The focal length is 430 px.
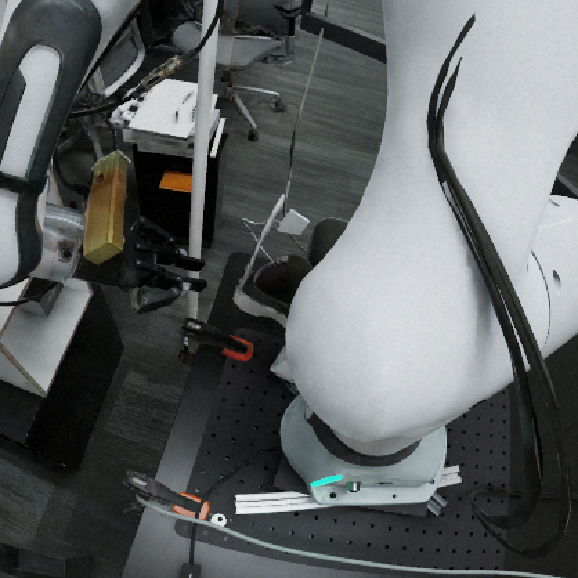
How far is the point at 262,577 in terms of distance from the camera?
17.94 inches

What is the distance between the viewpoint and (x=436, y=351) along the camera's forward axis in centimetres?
17.9

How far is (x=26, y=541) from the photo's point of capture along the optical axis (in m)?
1.05

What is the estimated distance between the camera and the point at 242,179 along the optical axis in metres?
2.05

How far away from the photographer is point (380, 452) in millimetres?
376

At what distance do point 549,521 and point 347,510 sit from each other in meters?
0.35

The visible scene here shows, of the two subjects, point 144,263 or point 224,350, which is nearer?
point 144,263

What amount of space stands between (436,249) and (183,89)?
140.9 cm

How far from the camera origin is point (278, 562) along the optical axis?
47.0 centimetres

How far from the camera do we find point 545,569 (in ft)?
1.62

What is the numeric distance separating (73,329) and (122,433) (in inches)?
20.70

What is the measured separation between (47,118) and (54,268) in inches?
9.12

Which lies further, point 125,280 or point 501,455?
point 501,455

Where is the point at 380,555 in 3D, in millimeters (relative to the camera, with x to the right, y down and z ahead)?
(126, 344, 481)

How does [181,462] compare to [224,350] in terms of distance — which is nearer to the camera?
[181,462]

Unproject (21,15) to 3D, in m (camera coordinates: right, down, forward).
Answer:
(-0.154, -0.157, 0.180)

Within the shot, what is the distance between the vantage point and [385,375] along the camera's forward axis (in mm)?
177
